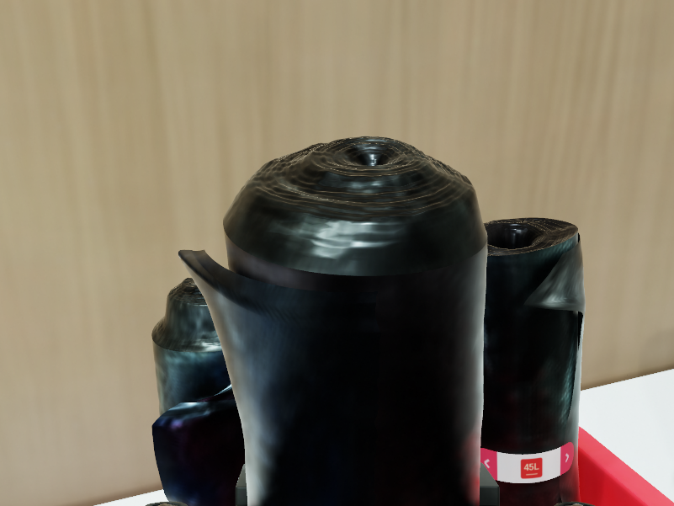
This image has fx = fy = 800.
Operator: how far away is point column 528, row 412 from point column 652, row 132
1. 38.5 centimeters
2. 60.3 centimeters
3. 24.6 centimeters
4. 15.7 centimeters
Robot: 3.
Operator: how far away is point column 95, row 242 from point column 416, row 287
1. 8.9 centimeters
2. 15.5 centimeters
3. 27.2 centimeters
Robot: 3.
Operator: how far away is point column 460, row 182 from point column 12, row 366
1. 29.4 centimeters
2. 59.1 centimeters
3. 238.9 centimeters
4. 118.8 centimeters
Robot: 1.
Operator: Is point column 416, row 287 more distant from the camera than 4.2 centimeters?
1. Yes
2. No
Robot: 1.
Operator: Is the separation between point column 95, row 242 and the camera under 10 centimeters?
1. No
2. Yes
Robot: 1.
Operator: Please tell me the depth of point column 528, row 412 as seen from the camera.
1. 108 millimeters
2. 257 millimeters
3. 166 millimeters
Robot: 2.
